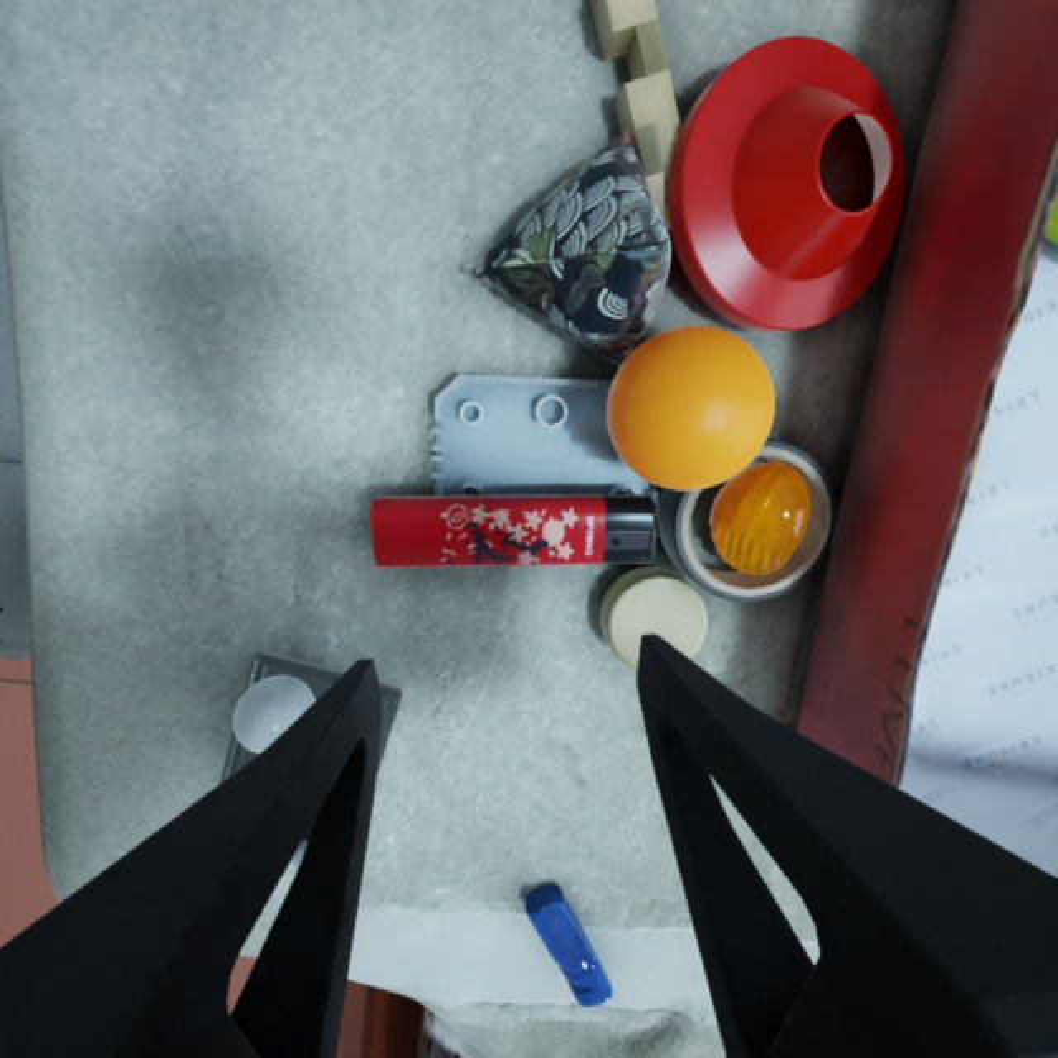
Question: How wide should I open the fingers to get around the red lighter at (x=564, y=541)?
(a) 0.031 m
(b) 0.020 m
Answer: (b)

Question: Tell me if the orange ping pong ball is wider than 0.09 m.
(a) No
(b) Yes
Answer: (a)

Question: I'm curious how long the red lighter at (x=564, y=541) is.
(a) 0.080 m
(b) 0.128 m
Answer: (a)

Question: How far away does the orange ping pong ball sit from the point where this was shot?
(a) 0.188 m
(b) 0.124 m
(c) 0.082 m
Answer: (b)

Question: What's the as-the-crow-flies distance from the red lighter at (x=564, y=541) to the black patterned fabric pouch at (x=617, y=240)?
(a) 0.077 m
(b) 0.018 m
(c) 0.161 m
(d) 0.037 m
Answer: (a)

